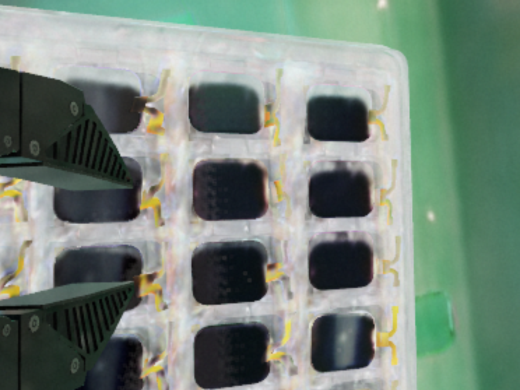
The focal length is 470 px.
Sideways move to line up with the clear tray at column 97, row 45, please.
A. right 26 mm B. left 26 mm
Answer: B.
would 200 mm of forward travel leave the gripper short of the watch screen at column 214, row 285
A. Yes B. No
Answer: B.
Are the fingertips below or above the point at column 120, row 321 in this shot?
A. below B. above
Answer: B.
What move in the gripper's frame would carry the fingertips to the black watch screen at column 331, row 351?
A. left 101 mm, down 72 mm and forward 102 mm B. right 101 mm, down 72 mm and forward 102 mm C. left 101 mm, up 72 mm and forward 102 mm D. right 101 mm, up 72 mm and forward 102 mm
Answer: B.
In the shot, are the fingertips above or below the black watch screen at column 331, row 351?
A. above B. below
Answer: A.
